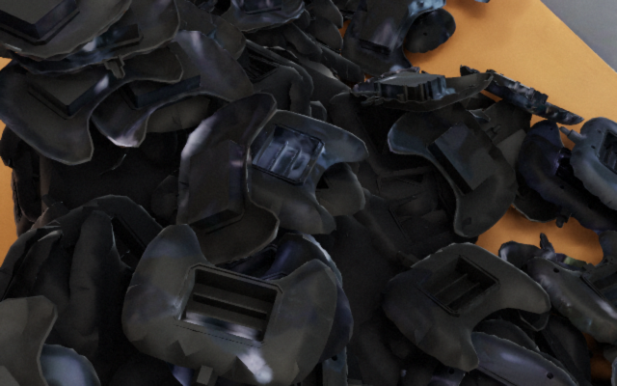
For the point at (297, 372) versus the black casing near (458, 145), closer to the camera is the point at (297, 372).
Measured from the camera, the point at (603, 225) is 0.63 m away.
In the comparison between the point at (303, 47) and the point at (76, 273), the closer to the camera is the point at (76, 273).
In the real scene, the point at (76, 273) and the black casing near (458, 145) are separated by 0.34 m, point to point.
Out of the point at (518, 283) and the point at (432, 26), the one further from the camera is the point at (432, 26).
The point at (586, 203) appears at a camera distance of 0.63 m.
